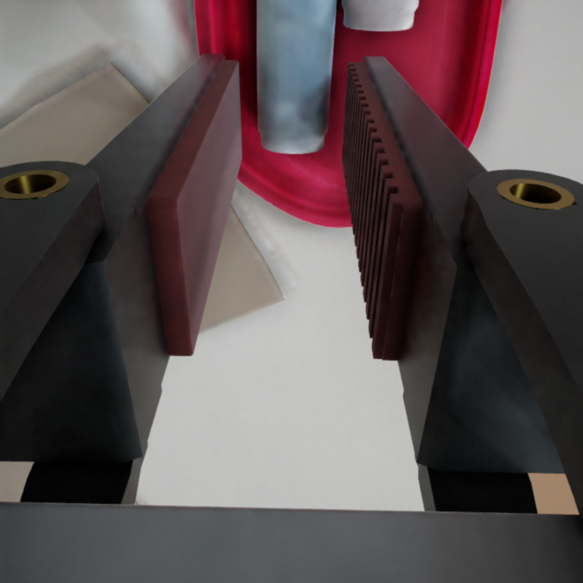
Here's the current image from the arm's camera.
(1) the depth at the light blue thread spool seen at (295,130)?
[A] 118 mm [B] 82 mm
Solution: A
(2) the depth at the point at (174,277)?
[A] 134 mm [B] 62 mm [C] 287 mm
Solution: B
(3) the depth at the point at (76,166)?
[A] 208 mm [B] 50 mm [C] 101 mm [D] 24 mm
Solution: B
(4) the depth at the point at (153,259)?
[A] 328 mm [B] 107 mm [C] 187 mm [D] 61 mm
Solution: D
(5) the depth at the point at (403,275)?
[A] 14 mm [B] 62 mm [C] 30 mm
Solution: B
(6) the depth at the point at (500,451)?
[A] 55 mm [B] 90 mm
Solution: A
(7) Compute the depth of the point at (392,115) in camera coordinates.
[A] 433 mm [B] 141 mm [C] 247 mm [D] 81 mm
Solution: D
(8) Please compute the straight-line distance between the point at (392,115) and the light blue thread spool seen at (295,130).
[A] 41 mm [B] 23 mm [C] 73 mm
Solution: A
